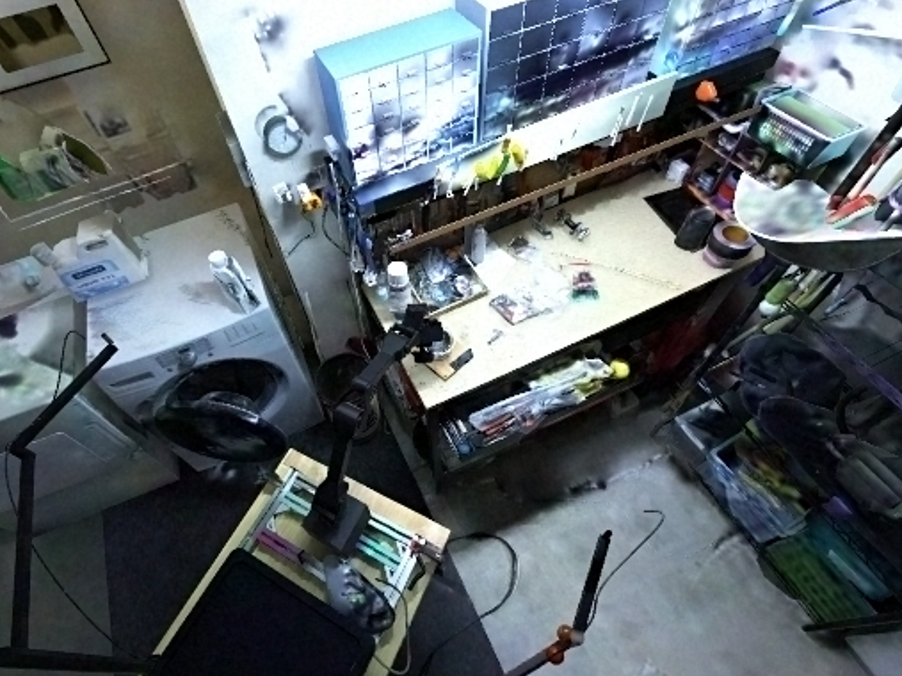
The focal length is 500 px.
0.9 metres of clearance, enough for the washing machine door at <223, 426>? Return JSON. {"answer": true}
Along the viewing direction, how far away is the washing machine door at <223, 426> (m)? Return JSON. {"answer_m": 1.89}
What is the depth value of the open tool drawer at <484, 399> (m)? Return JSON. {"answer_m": 1.86}
